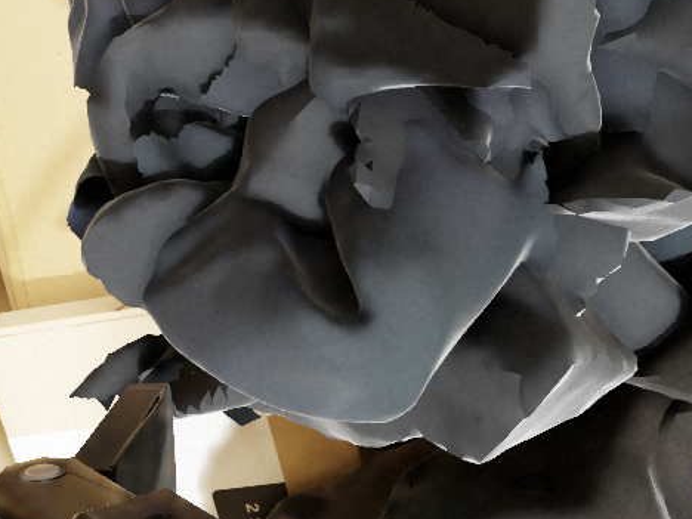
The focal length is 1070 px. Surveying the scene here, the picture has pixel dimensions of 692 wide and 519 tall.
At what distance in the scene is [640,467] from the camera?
1.111 feet

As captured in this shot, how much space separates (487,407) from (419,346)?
0.038 metres

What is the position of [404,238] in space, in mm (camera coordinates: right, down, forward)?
(14, -5, 254)

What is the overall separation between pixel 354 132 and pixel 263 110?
27mm

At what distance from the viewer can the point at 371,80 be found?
0.897ft

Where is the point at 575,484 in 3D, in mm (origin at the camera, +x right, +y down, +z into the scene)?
(73, 72, 338)

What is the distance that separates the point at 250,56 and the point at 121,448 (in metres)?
0.164

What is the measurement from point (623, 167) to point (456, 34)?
62 mm

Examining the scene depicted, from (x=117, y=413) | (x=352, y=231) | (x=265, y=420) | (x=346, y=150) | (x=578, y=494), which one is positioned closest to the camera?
(x=117, y=413)

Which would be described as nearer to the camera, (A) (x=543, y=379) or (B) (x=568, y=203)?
(A) (x=543, y=379)

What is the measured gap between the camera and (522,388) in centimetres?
26.1

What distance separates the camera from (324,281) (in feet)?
0.867

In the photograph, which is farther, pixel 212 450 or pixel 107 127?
pixel 212 450

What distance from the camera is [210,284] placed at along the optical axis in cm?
26.6

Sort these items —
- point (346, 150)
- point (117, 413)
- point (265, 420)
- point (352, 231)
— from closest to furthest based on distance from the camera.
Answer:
point (117, 413) < point (352, 231) < point (346, 150) < point (265, 420)

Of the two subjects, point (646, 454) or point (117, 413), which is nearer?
point (117, 413)

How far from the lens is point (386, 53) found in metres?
0.267

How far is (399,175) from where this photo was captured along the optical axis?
270 millimetres

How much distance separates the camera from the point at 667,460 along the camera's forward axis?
1.157ft

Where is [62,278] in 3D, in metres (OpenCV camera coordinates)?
(-0.130, 0.009, 0.496)

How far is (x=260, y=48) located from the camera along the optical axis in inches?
11.20

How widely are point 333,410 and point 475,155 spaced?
8.0 cm

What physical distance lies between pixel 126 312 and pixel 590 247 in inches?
8.75
